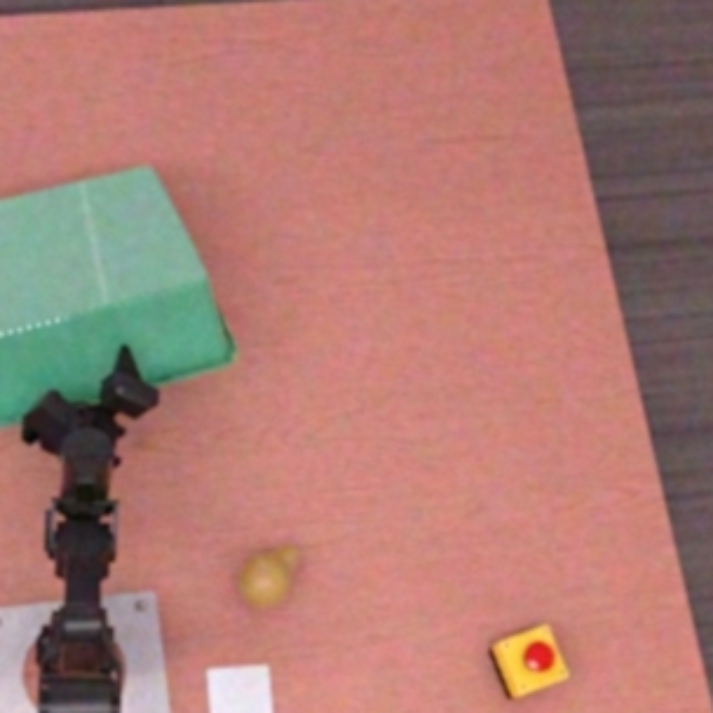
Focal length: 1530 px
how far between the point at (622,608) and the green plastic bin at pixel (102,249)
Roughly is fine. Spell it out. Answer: Eighty-one centimetres.
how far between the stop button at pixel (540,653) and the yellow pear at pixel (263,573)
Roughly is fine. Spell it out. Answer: Thirty-five centimetres.
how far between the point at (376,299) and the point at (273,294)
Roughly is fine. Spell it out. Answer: Fourteen centimetres.
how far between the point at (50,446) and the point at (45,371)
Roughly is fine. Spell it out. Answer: Ten centimetres.
